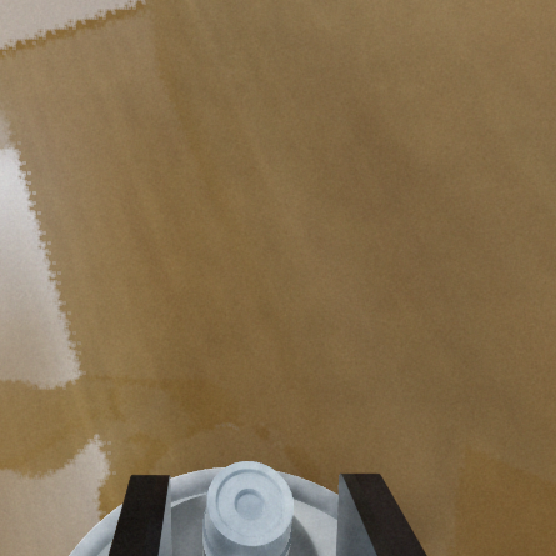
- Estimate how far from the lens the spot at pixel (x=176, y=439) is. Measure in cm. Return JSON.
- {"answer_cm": 21.2}
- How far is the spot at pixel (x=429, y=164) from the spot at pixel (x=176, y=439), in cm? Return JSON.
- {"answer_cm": 16.0}
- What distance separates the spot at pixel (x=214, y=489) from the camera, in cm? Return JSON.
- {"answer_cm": 10.9}
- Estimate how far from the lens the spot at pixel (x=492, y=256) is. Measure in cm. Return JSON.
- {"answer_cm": 24.4}
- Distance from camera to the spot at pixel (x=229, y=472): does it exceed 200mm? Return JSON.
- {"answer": false}
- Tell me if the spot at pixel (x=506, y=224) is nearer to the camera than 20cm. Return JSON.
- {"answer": false}
